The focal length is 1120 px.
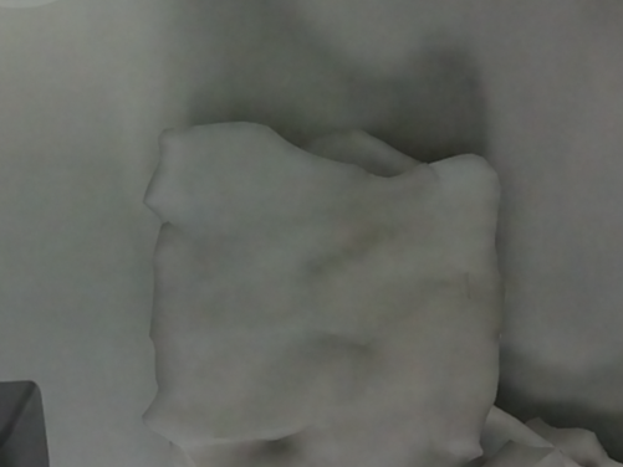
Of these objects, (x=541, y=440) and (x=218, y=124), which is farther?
(x=541, y=440)

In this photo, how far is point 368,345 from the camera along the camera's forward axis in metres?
0.138

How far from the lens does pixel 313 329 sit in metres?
0.132

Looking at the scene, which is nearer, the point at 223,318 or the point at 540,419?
the point at 223,318

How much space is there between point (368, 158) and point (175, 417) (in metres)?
0.040

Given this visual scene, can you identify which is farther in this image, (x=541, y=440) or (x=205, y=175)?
(x=541, y=440)

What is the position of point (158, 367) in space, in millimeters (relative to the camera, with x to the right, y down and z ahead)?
(-17, 15, 124)

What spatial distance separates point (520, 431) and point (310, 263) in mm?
37

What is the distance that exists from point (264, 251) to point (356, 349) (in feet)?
0.062

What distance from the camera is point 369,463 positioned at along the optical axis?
141mm

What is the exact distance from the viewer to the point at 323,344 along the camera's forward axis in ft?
0.446

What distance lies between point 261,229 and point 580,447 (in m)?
0.051

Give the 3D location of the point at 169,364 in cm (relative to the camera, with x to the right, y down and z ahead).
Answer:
(-1.6, 1.5, 12.4)

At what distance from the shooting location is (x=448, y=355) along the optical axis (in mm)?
141

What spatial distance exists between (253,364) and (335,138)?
31 millimetres

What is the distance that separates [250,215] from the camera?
0.127m

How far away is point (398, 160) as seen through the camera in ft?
0.449

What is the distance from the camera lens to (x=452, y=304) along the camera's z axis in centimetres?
13.9

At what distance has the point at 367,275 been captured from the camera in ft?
0.435

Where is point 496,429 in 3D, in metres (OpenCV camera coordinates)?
(0.023, 0.025, 0.148)

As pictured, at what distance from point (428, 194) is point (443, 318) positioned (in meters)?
0.017
